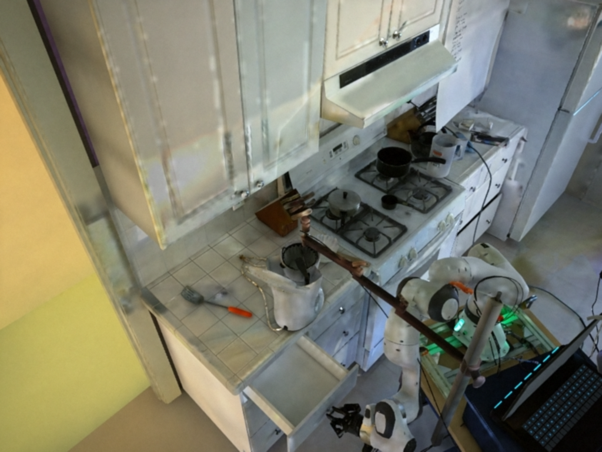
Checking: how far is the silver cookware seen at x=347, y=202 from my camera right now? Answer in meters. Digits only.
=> 2.21
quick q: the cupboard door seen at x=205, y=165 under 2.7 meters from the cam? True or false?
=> true
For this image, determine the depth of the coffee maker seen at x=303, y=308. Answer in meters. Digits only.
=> 1.71
